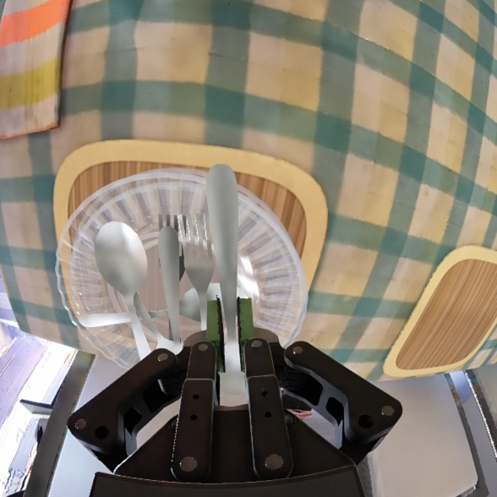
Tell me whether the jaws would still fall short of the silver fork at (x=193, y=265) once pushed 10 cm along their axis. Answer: No
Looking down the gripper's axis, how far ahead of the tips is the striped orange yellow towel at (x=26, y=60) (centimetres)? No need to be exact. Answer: 9 cm
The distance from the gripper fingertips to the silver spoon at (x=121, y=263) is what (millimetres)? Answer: 88 mm
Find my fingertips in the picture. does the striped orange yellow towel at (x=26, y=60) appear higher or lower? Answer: Higher
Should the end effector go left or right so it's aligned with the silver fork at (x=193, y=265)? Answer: Left
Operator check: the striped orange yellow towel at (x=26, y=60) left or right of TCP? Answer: Left
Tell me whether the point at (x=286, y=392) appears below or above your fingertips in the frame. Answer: Below
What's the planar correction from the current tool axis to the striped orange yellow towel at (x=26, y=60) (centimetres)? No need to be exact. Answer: Left: 20 cm / up: 21 cm
